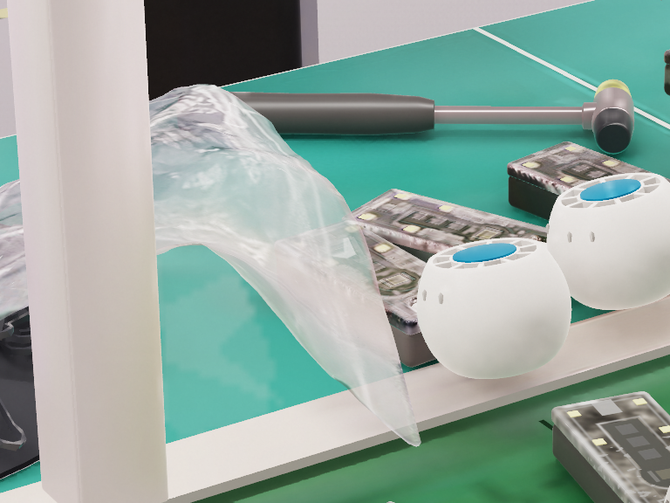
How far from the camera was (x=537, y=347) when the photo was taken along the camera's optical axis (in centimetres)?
113.2

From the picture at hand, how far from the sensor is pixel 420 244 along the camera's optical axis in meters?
1.255

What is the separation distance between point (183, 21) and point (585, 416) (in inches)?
28.19

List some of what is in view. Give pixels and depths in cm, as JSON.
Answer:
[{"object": "small hammer", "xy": [608, 120], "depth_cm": 138.8}]

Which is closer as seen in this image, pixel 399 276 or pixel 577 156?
pixel 399 276

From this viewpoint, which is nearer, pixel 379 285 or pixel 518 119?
pixel 379 285

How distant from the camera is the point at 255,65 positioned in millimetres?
1775

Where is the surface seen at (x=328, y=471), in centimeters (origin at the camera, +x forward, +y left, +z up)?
(112.5, 0.3, -9.0)

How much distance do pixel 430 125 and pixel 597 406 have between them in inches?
13.06

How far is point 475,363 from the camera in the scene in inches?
44.61

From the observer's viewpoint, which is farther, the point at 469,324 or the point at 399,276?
the point at 399,276

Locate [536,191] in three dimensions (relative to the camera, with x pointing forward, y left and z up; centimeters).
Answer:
(132.1, -9.7, 2.9)

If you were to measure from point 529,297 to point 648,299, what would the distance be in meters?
0.090

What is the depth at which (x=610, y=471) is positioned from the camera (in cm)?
107.1

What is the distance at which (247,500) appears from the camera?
110.6 centimetres

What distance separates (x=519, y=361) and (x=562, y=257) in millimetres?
81

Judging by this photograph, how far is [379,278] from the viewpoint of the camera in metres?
1.215

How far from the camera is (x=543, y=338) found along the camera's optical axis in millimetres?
1132
